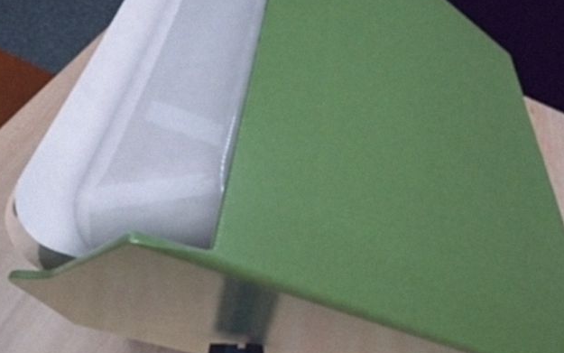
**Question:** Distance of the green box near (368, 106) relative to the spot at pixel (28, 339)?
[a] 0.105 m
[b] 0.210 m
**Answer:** b

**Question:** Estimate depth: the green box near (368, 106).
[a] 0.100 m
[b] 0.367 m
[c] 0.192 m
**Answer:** a

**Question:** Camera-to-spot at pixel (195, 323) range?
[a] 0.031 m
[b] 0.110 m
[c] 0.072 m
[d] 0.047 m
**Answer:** b

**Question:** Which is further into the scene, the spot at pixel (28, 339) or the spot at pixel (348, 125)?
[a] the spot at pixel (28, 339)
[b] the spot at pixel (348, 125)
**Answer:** a

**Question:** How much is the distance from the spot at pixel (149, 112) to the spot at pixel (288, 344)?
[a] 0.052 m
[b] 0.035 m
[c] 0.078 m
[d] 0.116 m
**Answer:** c

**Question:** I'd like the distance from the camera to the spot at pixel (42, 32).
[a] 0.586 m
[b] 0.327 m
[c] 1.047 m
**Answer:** c

